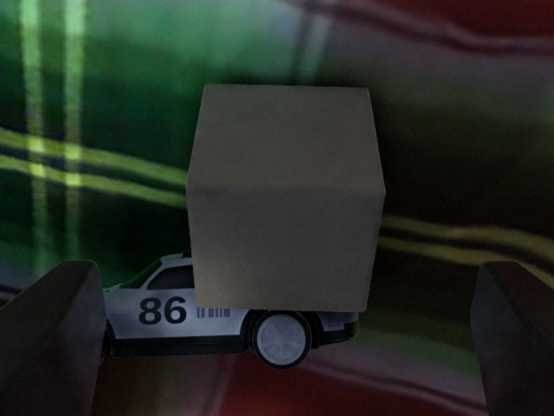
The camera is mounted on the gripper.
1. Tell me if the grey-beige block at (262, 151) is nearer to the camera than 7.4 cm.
No.
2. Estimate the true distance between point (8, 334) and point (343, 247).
Roughly 5 cm.
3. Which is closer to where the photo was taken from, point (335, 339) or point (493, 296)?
Going with point (493, 296).
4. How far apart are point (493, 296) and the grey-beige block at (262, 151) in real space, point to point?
approx 4 cm
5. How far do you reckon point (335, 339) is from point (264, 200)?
Roughly 3 cm.
